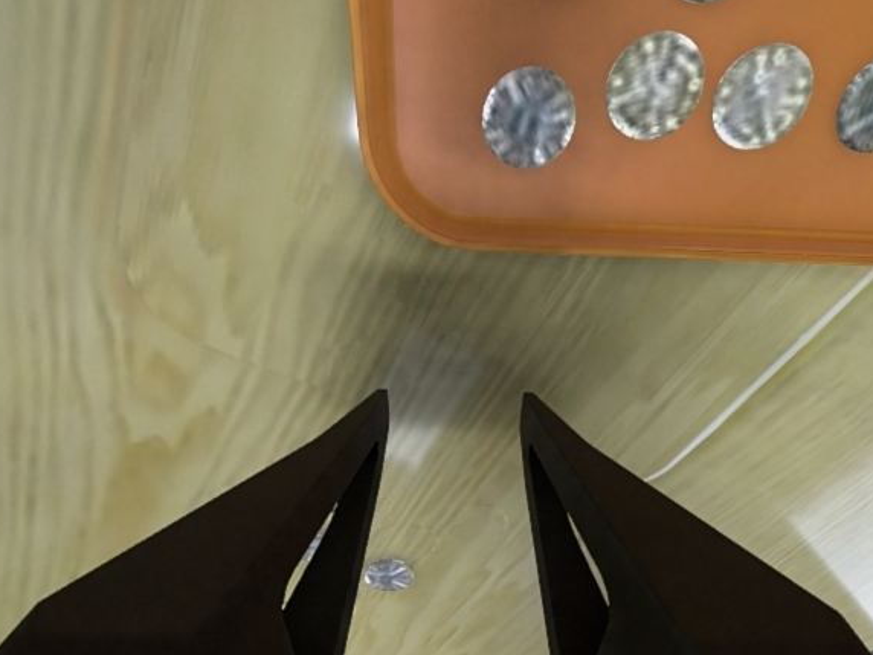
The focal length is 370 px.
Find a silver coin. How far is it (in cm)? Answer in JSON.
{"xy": [383, 577], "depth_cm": 19.0}
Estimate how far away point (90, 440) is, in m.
0.152
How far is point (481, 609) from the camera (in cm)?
20.7
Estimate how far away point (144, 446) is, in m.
0.154
